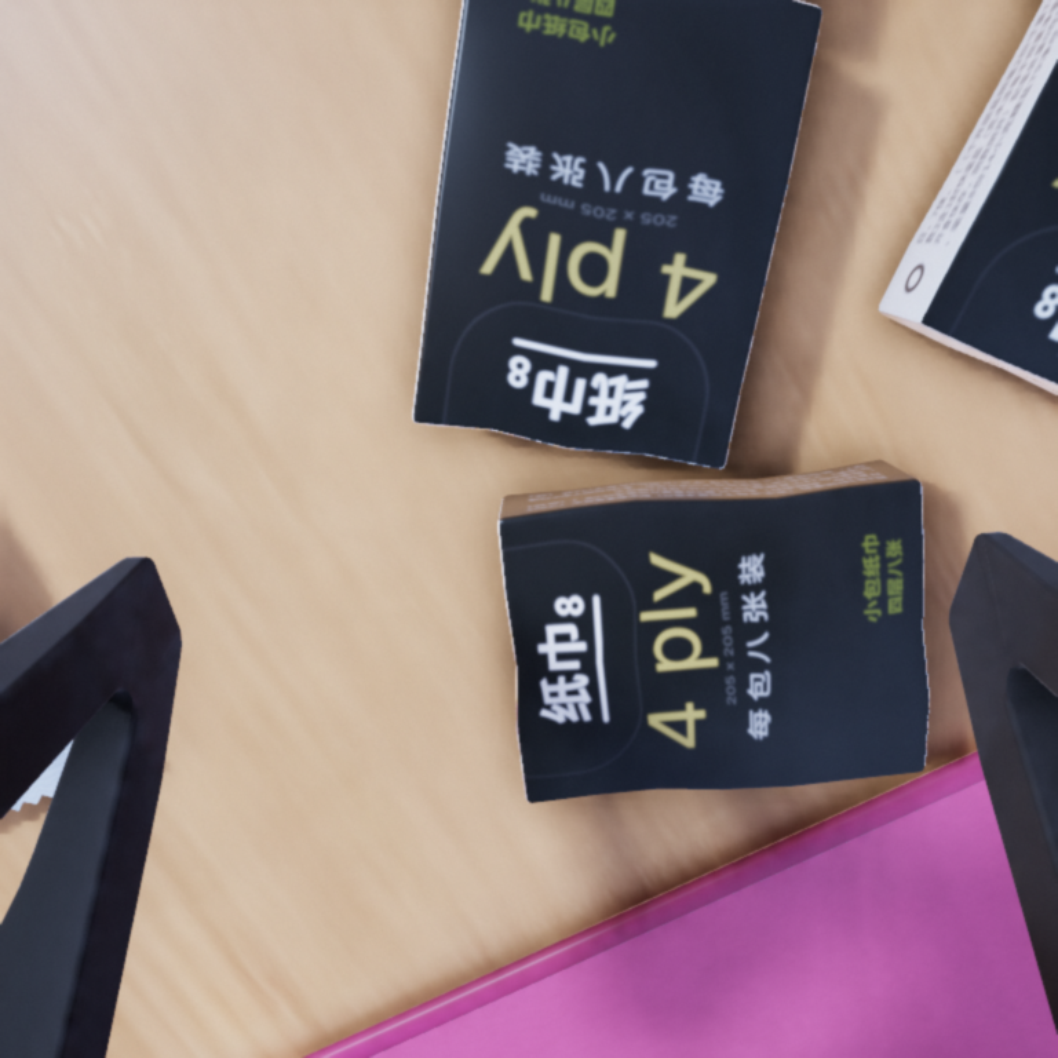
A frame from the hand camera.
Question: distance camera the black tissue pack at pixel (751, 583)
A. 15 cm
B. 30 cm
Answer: A

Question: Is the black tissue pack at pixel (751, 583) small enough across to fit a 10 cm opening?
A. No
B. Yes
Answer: B

